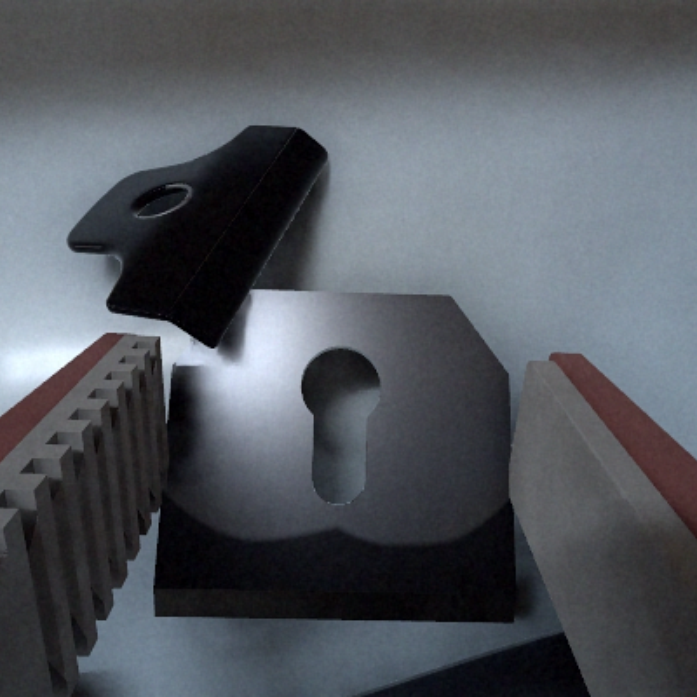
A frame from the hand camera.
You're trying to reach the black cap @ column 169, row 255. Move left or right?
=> left
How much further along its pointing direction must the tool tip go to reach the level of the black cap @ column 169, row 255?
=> 1.1 cm
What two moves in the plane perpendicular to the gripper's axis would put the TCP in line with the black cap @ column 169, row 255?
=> 2.2 cm left, 1.8 cm up
